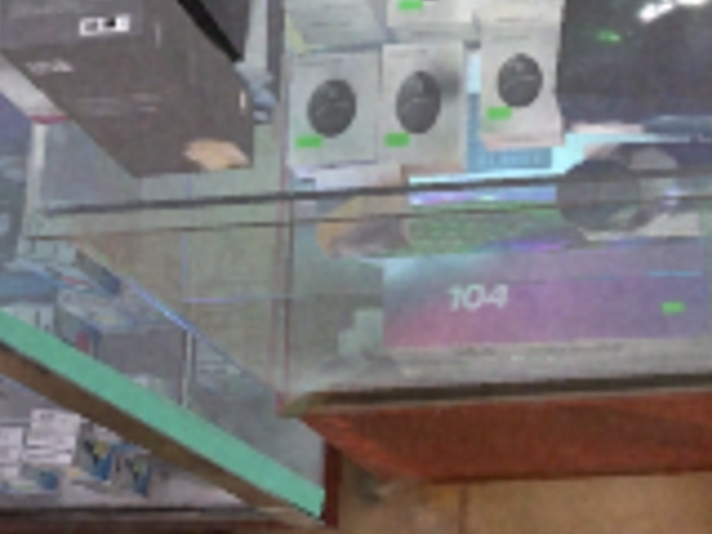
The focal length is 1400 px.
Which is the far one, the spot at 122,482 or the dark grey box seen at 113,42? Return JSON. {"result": "spot at 122,482"}
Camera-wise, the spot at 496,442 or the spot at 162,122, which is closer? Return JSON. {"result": "spot at 162,122"}
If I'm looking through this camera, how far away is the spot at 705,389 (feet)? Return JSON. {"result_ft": 4.2}
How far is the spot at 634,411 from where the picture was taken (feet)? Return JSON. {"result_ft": 4.6}
